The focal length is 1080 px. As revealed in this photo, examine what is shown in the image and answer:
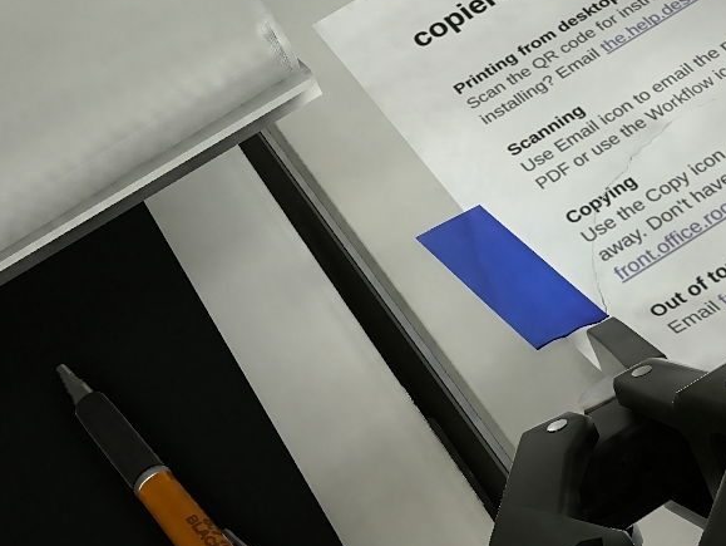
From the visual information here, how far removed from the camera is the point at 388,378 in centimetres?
32.4

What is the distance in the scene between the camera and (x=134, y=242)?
1.215ft

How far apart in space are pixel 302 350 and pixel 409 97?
0.373 ft

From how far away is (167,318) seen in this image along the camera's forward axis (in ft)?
1.153

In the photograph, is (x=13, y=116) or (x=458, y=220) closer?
(x=13, y=116)

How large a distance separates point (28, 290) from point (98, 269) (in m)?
0.025

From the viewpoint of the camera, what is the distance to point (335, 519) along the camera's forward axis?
305 mm

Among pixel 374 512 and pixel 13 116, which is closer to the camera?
pixel 13 116

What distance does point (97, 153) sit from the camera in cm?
12.5

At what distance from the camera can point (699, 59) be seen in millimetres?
378

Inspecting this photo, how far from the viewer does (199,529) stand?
0.981 feet

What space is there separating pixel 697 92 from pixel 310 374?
0.165 metres

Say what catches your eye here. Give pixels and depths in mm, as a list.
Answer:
- orange pen (134,463): 314 mm

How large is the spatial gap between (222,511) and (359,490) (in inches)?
1.59

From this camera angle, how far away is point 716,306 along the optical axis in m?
0.327

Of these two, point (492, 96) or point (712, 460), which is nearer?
point (712, 460)

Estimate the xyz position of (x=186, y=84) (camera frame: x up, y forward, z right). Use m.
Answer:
(0.022, 0.125, -0.020)

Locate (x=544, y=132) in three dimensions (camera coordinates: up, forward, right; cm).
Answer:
(4.9, 37.6, 6.3)
